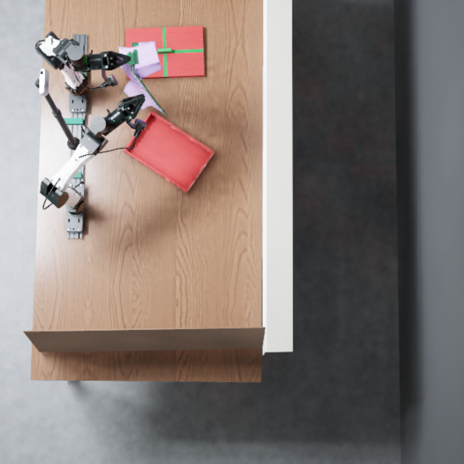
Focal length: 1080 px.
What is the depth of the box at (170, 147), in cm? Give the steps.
True size ~ 20.9 cm
Edge pixels: (155, 172), (182, 130)
Apparent size = sqrt((182 - 155)**2 + (172 - 130)**2) = 50 px
Depth = focal length * true size / apparent size = 1080 * 20.9 / 50 = 451.4 cm
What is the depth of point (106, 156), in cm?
448.0
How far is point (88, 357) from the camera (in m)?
4.347
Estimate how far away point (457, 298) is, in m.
3.805
